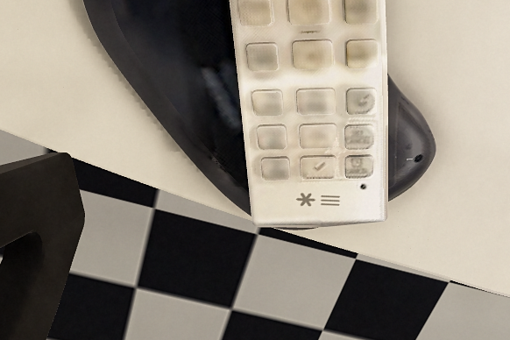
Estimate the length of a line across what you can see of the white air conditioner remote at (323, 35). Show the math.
Actual size ≈ 4.4 cm
Endpoints: (233, 38), (386, 33)
Size in the image = sqrt((386 - 233)^2 + (38 - 33)^2) = 153 px
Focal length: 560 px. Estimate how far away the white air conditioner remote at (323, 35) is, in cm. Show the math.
Distance from the camera = focal length * actual size / size in the image = 560 * 4.4 / 153 = 16.1 cm
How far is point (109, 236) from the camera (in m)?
1.173
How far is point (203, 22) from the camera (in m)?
0.179
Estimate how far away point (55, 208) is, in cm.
8.9
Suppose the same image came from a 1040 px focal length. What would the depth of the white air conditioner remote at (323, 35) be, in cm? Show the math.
Distance from the camera = focal length * actual size / size in the image = 1040 * 4.4 / 153 = 29.9 cm
